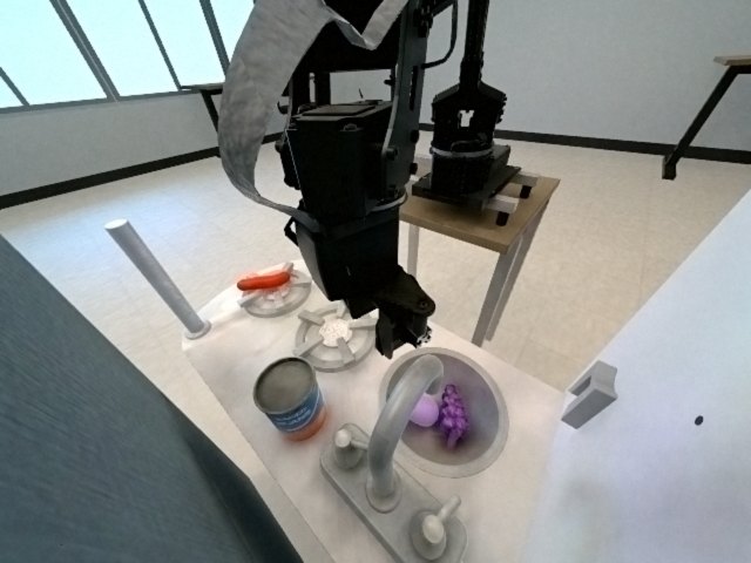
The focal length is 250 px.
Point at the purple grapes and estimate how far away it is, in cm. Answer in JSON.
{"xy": [458, 425], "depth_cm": 32.4}
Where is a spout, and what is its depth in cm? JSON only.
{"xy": [396, 407], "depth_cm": 17.2}
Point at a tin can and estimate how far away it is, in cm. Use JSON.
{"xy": [296, 412], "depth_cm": 25.1}
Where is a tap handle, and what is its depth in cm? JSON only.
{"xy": [346, 456], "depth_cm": 25.5}
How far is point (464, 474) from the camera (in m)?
0.271
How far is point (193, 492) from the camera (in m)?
0.240
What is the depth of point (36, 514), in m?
0.089
